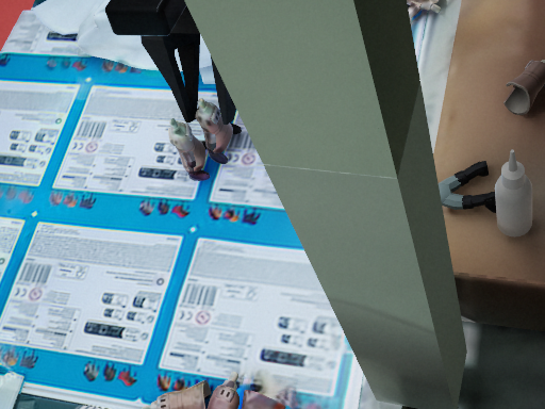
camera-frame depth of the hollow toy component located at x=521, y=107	61 cm.
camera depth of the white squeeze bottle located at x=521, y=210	54 cm.
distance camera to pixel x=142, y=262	70 cm.
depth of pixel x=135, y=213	72 cm.
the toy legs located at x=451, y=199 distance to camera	58 cm.
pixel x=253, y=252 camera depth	68 cm.
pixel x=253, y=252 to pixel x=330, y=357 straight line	11 cm.
